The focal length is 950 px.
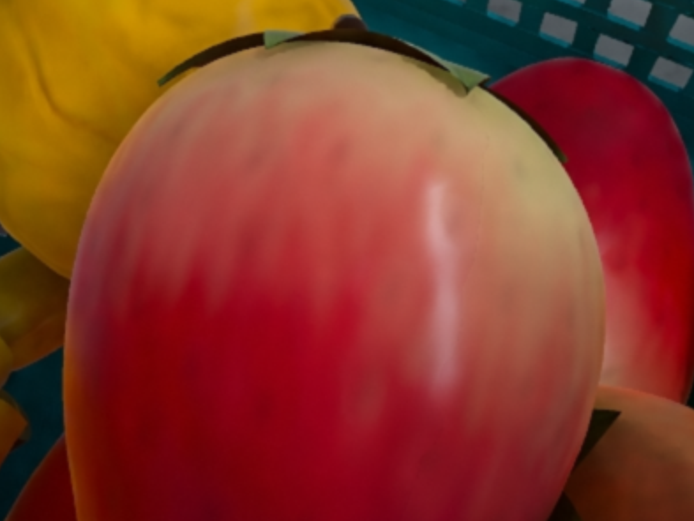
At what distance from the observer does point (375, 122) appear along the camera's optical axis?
0.082m

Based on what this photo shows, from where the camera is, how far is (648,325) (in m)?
0.137

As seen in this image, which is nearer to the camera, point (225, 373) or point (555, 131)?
point (225, 373)

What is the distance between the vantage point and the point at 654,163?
0.485 ft

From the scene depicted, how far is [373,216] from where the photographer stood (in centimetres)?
7.9

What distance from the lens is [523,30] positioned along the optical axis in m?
0.175

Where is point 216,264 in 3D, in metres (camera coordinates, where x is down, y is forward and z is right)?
(0.000, 0.081, -0.011)

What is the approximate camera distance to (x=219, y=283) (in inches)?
3.17

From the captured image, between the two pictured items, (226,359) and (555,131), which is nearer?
(226,359)

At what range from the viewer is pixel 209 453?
0.081m

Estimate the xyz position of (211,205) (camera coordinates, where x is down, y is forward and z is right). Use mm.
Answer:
(-5, 83, -12)

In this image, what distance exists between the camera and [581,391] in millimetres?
87

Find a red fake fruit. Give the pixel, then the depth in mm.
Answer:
(410, 366), 78 mm

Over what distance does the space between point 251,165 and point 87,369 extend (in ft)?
0.087

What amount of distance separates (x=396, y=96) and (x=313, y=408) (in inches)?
1.11

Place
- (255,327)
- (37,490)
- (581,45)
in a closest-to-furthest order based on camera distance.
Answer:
(255,327), (37,490), (581,45)

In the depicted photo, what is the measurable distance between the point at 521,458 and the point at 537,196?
23mm
